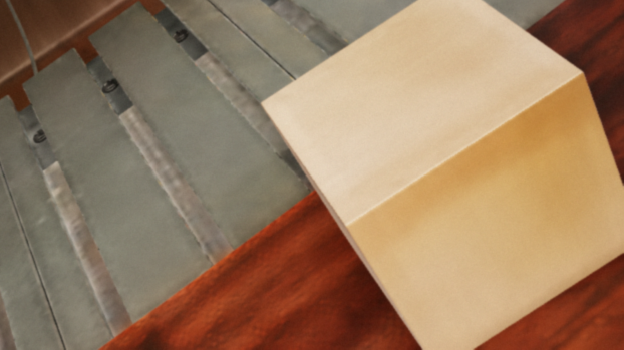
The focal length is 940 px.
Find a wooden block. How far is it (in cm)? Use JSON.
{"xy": [446, 221], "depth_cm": 20.9}
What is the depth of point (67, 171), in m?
0.39
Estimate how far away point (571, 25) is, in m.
0.30
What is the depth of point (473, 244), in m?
0.22
